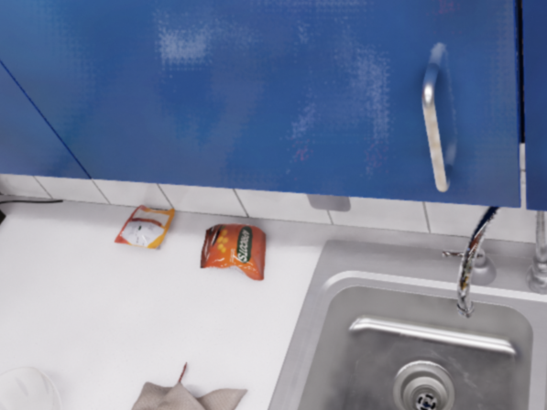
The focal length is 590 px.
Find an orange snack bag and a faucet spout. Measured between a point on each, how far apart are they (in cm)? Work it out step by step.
Orange snack bag: at (227, 250), depth ≈ 123.0 cm
Faucet spout: at (488, 218), depth ≈ 76.7 cm
Difference across the image ≈ 38.8 cm
Depth difference = 123.0 − 76.7 = 46.3 cm
Total distance = √(difference across the image² + depth difference²) = √(38.8² + 46.3²) = 60.4 cm
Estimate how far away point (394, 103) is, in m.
0.438
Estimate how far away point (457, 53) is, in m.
0.386
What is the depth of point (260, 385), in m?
1.059
